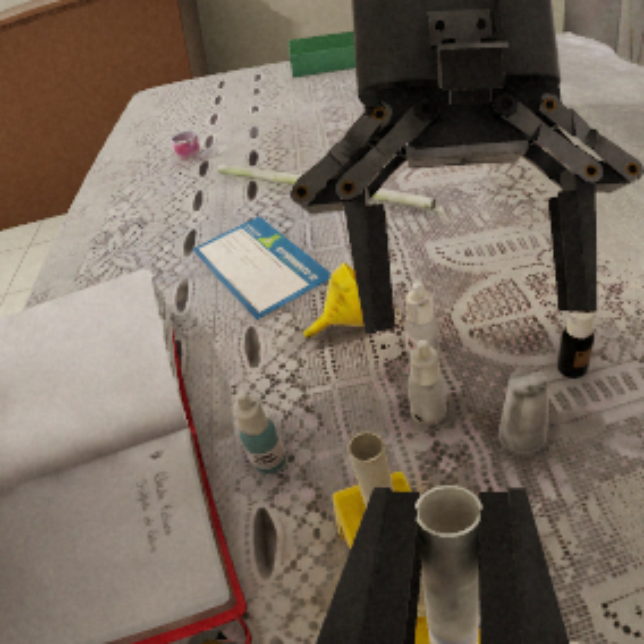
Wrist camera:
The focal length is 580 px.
As seen in the photo, which lies farther from the camera: the small beaker @ 518,438 or the blue white card @ 282,280? Answer: the blue white card
From the camera, how far is the open notebook @ 121,495 (centimetres)? Answer: ~35.6 centimeters
i need the depth for the long green box @ 332,48
(in centimetres) Answer: ~91.1 centimeters
In this picture, how far from the camera is pixel 139,316 (centimetres)? Answer: ~42.5 centimeters
Find the depth of pixel 402,633. (in centimetres) Answer: ~10.2 centimeters
From the camera, how far is pixel 581,304 (centimetres)? Answer: ~22.9 centimeters
How far from the camera would you say pixel 547,134 is (centimetres)? Answer: ~22.3 centimeters
Determine whether pixel 493,602 is located at a distance greater than 20 centimeters from the camera. Reply YES or NO. Answer: NO
